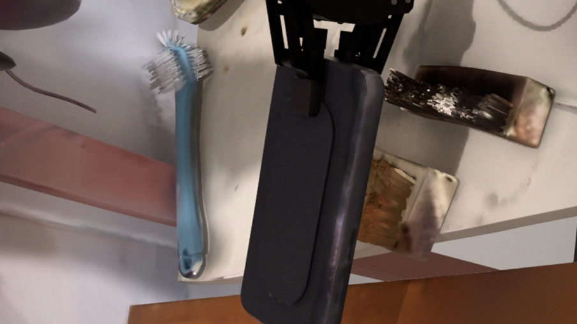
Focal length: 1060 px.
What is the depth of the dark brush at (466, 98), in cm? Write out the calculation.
Physical size ~ 3.5 cm
Endpoints: (459, 124), (475, 68)
Apparent size = sqrt((475 - 459)**2 + (124 - 68)**2) = 58 px
Distance = focal length * physical size / apparent size = 1060 * 3.5 / 58 = 64.0 cm
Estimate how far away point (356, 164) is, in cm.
56.6
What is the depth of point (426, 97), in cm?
62.2
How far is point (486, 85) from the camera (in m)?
0.615
